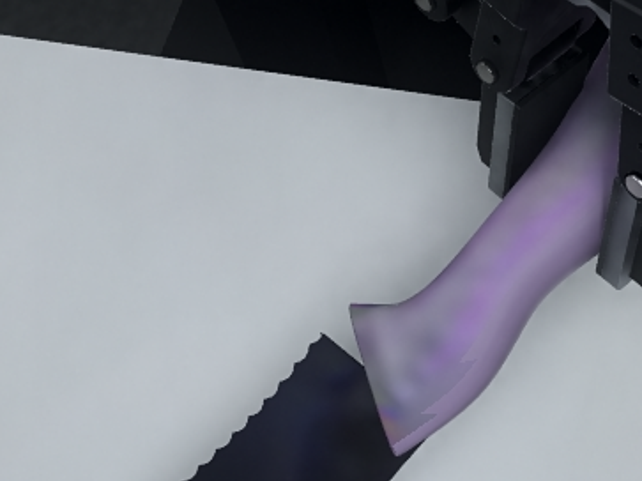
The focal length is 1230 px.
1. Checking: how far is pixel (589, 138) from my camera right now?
265 mm
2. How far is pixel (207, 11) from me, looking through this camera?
1325 mm
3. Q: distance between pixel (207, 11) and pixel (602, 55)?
1090 mm
